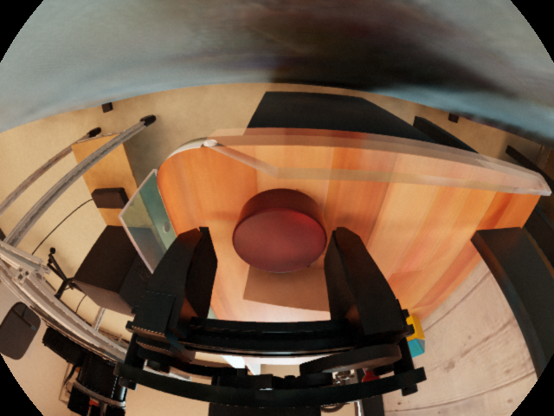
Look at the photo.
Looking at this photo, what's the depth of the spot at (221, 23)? 0.099 meters
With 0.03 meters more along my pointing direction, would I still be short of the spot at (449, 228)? No
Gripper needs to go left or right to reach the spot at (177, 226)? Left
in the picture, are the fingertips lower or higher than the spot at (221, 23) Lower
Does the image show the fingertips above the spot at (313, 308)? Yes
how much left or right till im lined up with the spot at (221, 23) Left by 0.033 meters
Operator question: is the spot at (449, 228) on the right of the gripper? Yes
